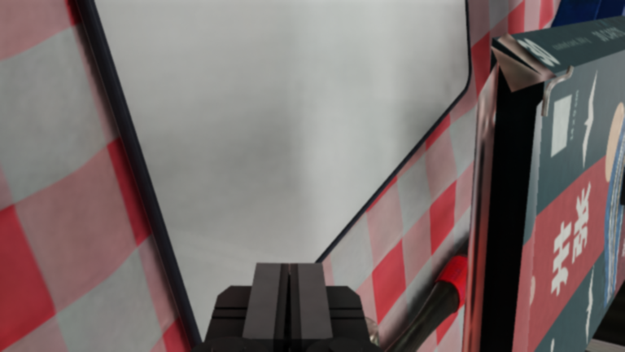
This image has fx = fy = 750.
<question>what's the side-to-side gap from the fingers to point (x=364, y=103)
(in mm)</question>
<answer>right 37</answer>
<question>my fingertips and point (x=435, y=158), less than 590 mm apart? Reply YES or NO.</question>
<answer>YES</answer>
<question>How far away along the pointing direction is point (x=364, y=103) from the gripper fingertips (mm)?</question>
<answer>253</answer>
